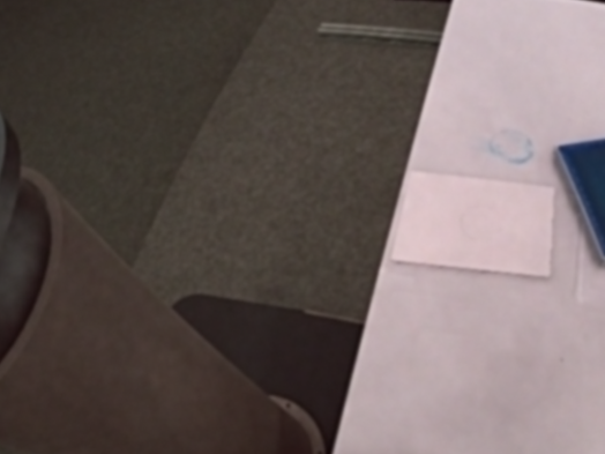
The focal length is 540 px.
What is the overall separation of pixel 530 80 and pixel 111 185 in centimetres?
122.9

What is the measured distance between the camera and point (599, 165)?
484 mm

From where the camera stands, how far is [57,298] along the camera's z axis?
0.842 feet

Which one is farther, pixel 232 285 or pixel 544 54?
pixel 232 285

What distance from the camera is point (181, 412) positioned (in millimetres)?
383

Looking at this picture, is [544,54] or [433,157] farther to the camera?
[544,54]

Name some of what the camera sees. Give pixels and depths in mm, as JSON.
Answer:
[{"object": "white paper sheet", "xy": [453, 233], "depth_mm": 495}]

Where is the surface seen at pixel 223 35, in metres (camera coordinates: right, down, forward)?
(-0.284, -0.643, 1.766)

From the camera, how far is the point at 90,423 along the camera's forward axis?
301 millimetres

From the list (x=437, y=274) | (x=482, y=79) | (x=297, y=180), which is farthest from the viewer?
(x=297, y=180)

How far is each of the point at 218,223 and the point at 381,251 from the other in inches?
16.23

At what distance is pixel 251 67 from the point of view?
163.2 centimetres

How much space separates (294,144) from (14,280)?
1205mm

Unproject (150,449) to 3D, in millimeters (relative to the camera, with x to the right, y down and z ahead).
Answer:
(-116, 158, 366)

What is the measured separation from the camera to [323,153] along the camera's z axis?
1.38m

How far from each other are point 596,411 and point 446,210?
0.23 m

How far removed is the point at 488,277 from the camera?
1.522ft

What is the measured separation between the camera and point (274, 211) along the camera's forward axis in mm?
1314
